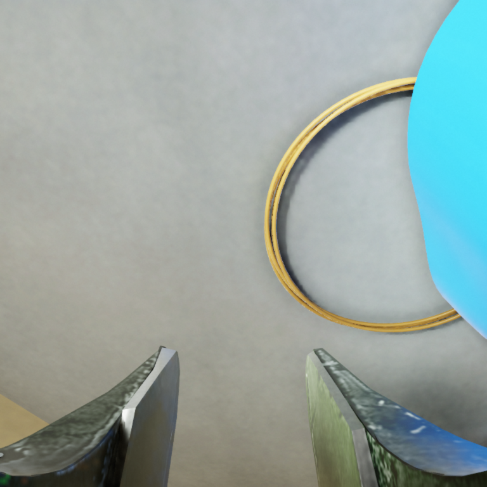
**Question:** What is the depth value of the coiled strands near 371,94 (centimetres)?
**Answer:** 19.0 cm.

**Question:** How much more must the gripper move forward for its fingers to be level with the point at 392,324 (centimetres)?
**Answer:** 6.9 cm.

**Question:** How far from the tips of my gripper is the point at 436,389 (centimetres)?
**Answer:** 18.2 cm.

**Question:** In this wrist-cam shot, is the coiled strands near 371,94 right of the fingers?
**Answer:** Yep.

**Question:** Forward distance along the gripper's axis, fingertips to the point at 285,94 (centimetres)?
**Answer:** 9.9 cm.

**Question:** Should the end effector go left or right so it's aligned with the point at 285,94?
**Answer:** Right.

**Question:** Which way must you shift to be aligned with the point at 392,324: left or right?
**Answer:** Right.

